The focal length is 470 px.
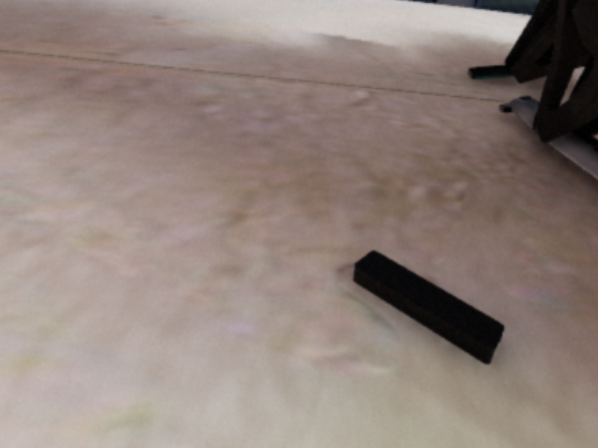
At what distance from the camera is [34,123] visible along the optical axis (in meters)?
0.204

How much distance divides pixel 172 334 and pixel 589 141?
7.25 inches

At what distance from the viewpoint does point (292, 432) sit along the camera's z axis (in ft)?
0.252

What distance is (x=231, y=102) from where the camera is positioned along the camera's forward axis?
9.77 inches

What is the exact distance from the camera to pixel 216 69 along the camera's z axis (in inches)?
12.19

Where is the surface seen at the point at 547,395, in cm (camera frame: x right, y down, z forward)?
(4.8, 3.3, 8.3)

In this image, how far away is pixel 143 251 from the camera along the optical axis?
0.411ft

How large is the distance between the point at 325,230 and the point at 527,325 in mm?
61

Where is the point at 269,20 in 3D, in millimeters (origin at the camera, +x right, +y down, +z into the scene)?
(-24, -203, 522)

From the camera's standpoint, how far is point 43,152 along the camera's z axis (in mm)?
179

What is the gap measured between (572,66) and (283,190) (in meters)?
0.140

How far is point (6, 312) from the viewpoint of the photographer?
10.4 centimetres

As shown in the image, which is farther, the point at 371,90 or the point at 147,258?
the point at 371,90

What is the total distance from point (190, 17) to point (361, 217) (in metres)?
0.410

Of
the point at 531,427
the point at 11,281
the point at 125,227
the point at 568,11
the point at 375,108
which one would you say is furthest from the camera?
the point at 375,108

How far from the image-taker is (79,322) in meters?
0.101

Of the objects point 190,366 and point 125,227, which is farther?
point 125,227
